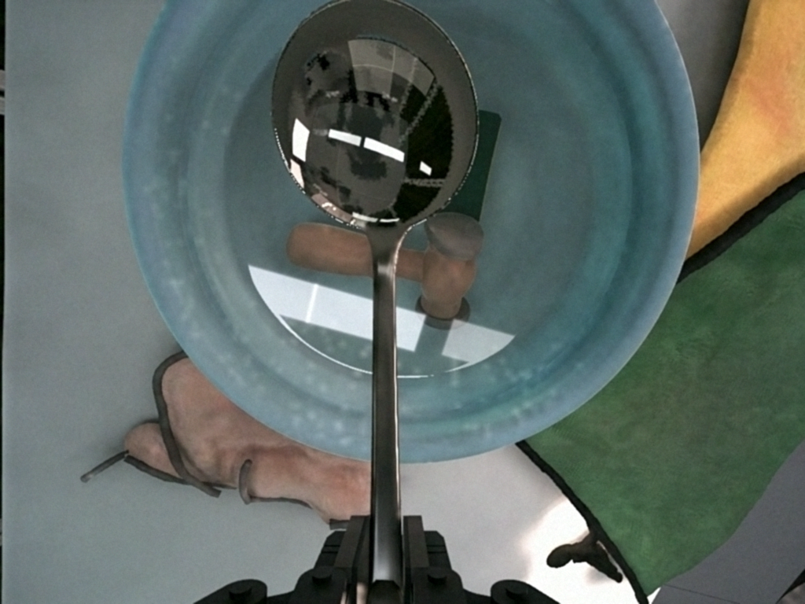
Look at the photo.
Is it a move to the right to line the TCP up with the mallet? yep
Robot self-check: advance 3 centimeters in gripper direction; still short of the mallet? yep
